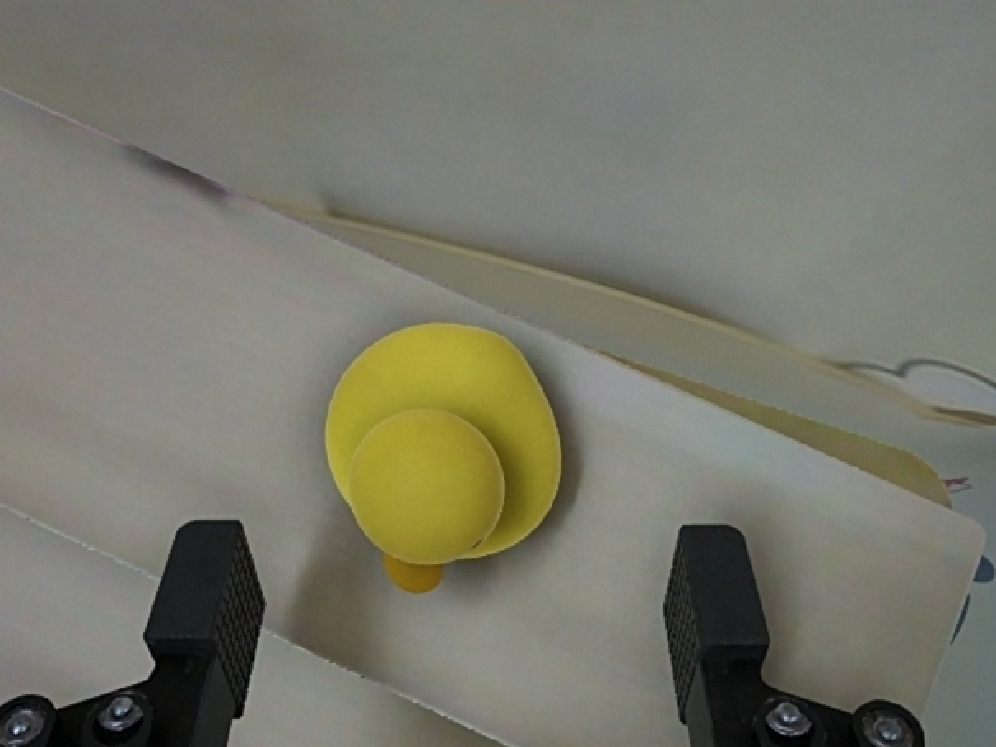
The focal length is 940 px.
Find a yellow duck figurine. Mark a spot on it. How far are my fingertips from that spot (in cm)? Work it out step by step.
Where the fingertips would meet: at (461, 588), depth ≈ 12.1 cm
Yellow duck figurine: at (400, 453), depth ≈ 11.7 cm
Ahead = object depth − fingertip depth = 11.7 − 12.1 = -0.4 cm
Right of the fingertips ≈ -0.7 cm
Down from the fingertips ≈ -1.7 cm
Distance = √(ahead² + right² + down²) = √((-0.4)² + (-0.7)² + (-1.7)²) = 1.9 cm
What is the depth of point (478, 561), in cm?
15.0
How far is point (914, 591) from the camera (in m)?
0.150
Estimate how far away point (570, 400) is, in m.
0.153
